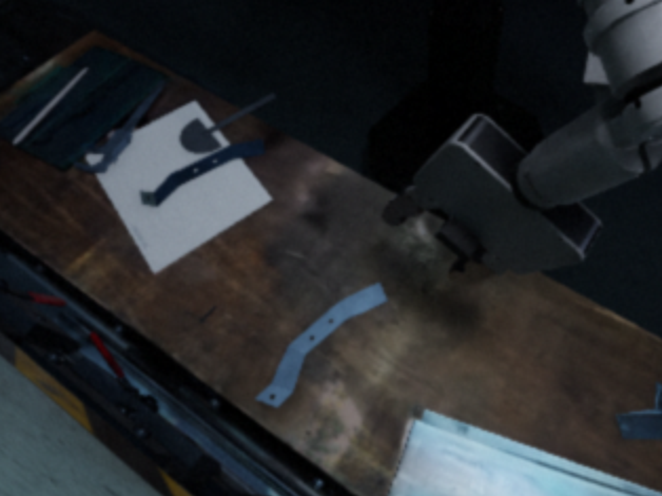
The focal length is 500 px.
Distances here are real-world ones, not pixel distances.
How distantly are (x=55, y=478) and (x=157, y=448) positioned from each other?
167mm

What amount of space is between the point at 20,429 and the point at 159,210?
2.254 ft

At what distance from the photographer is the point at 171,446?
491mm

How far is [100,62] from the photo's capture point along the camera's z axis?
114.3 centimetres

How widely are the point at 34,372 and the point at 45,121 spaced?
2.684 feet

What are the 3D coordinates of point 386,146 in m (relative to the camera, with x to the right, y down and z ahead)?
(0.201, -0.334, 1.581)

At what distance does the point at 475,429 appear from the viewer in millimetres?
698

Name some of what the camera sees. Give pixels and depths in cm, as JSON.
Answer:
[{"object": "blue bent metal strip", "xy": [176, 176], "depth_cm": 97.7}, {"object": "vernier caliper", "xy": [108, 155], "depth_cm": 102.0}]

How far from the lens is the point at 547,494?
646 millimetres

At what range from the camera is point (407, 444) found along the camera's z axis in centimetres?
71.0

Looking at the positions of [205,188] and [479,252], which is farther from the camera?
[205,188]

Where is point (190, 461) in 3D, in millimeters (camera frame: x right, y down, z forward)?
(-103, 171, 483)

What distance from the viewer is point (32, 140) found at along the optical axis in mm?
1063

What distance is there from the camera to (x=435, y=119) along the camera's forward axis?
1.398 m

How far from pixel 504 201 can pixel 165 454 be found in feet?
1.064

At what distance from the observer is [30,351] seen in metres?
0.469
